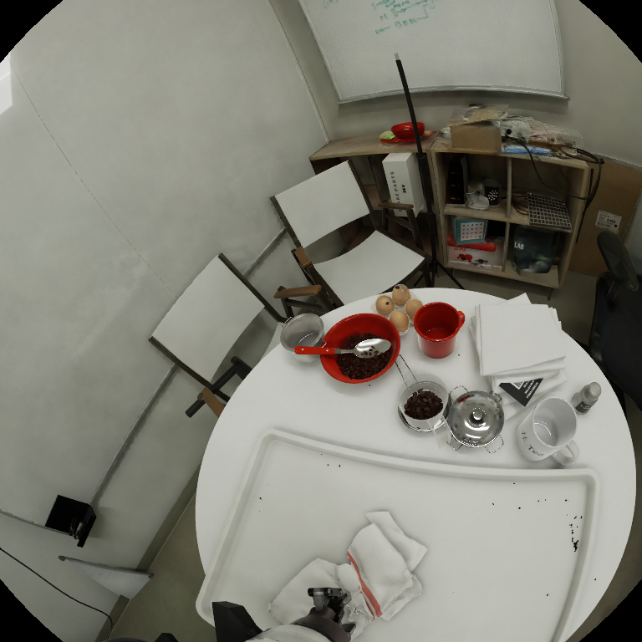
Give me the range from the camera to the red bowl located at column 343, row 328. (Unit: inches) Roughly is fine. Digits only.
24
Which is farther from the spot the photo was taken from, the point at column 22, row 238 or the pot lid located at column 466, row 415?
point at column 22, row 238
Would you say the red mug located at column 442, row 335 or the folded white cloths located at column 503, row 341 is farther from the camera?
red mug
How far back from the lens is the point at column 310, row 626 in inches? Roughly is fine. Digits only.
6
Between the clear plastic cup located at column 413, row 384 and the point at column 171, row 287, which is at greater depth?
point at column 171, row 287
